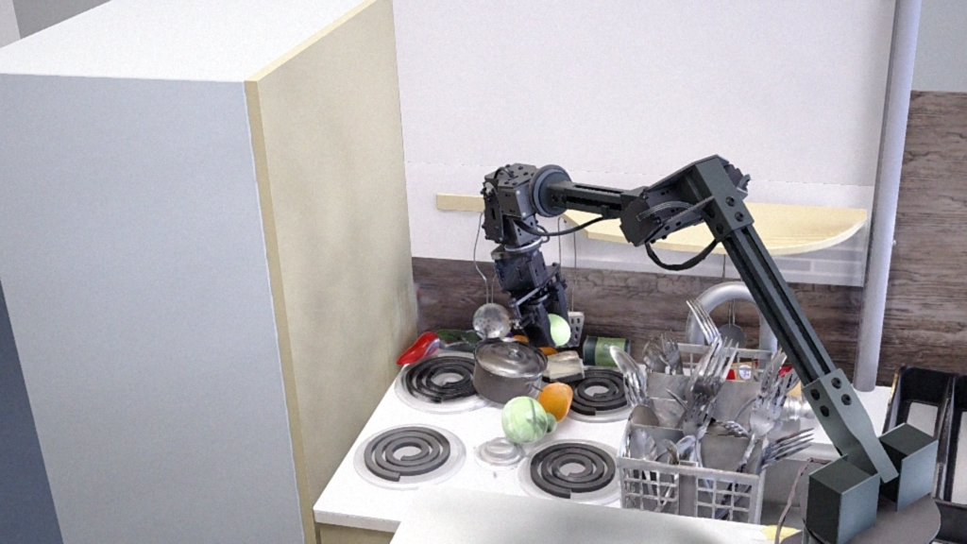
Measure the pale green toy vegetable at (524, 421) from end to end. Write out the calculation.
True size ≈ 5.5 cm
Opposite edges: (506, 405), (542, 437)
Size in pixels = √((542 - 506)² + (437 - 405)²) = 48 px
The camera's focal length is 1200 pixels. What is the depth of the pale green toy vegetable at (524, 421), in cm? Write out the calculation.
Depth = focal length · true size / size in pixels = 1200 · 5.5 / 48 = 137.5 cm
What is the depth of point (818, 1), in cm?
129.2
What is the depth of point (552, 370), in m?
1.496
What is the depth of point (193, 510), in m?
1.336
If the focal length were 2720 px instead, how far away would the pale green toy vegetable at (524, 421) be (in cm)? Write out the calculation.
Depth = focal length · true size / size in pixels = 2720 · 5.5 / 48 = 311.7 cm
